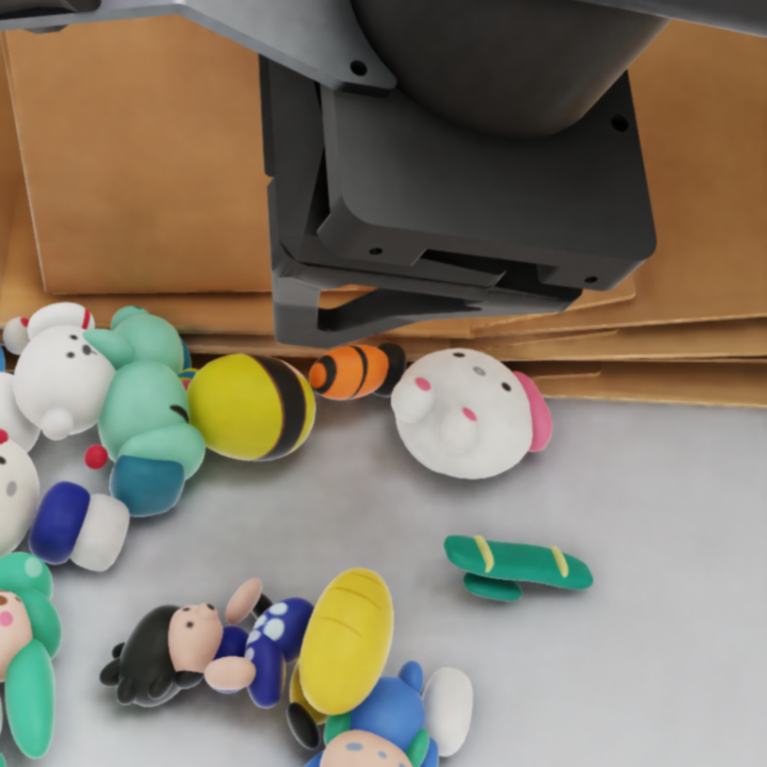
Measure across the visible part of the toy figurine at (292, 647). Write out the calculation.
True size: about 6.7 cm
Endpoints: (146, 613), (383, 669)
Size in the image = sqrt((383 - 146)^2 + (669 - 613)^2) = 244 px
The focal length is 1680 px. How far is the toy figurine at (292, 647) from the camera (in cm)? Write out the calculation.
Distance from the camera = focal length * true size / size in the image = 1680 * 6.7 / 244 = 46.1 cm
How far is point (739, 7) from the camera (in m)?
0.27
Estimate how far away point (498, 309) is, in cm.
35.2
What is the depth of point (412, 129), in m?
0.31
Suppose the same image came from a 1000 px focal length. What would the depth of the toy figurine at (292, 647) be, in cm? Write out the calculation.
Distance from the camera = focal length * true size / size in the image = 1000 * 6.7 / 244 = 27.5 cm
